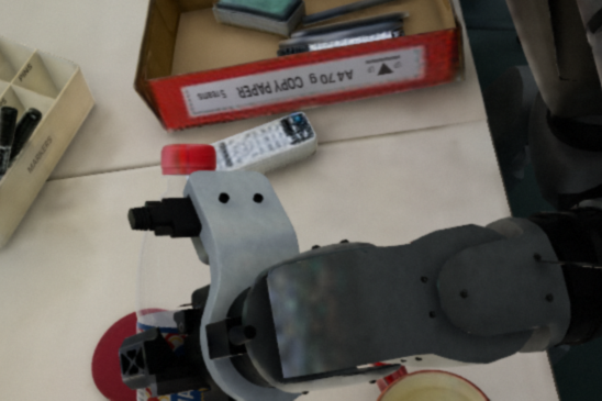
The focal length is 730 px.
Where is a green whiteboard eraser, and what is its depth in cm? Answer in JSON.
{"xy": [262, 8], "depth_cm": 86.1}
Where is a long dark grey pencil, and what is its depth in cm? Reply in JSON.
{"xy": [325, 15], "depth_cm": 86.9}
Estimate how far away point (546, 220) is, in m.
0.32
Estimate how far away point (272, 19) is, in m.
0.86
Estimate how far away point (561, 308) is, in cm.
29.6
